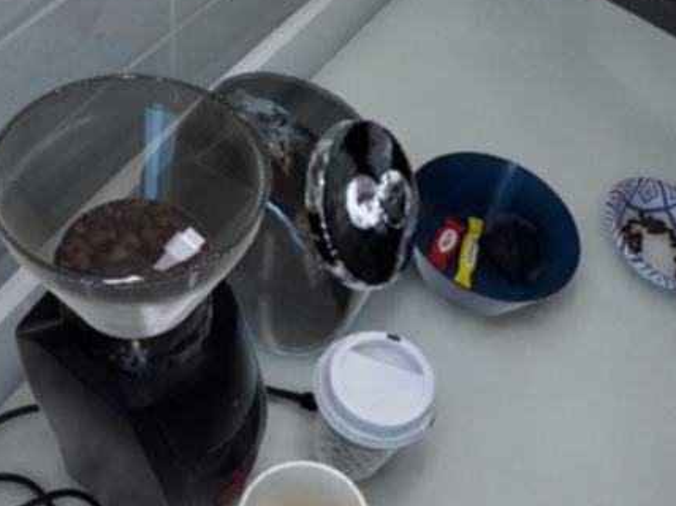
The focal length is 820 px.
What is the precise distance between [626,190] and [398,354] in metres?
0.418

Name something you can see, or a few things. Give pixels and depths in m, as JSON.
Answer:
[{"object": "black coffee grinder", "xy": [105, 397], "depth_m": 0.428}]

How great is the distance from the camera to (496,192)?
82.1cm

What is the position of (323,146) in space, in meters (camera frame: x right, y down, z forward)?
(-0.009, -0.076, 0.583)

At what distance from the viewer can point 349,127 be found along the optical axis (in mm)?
596

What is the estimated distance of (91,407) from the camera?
0.443 meters

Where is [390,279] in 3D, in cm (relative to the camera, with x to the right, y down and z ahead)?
(4.0, 2.0, 63.0)

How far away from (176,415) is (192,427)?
0.054 feet

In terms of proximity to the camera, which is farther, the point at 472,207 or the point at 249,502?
the point at 472,207

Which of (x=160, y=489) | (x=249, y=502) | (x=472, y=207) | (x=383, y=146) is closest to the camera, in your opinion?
(x=160, y=489)

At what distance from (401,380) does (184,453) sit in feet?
0.559

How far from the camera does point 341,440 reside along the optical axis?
1.885ft

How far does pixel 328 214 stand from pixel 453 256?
26.2 centimetres

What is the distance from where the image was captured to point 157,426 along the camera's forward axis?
1.457ft

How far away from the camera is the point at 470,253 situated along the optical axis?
0.797 m

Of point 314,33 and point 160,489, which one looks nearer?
point 160,489

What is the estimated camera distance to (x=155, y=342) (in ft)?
1.382

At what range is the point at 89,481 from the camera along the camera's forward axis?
0.564 m
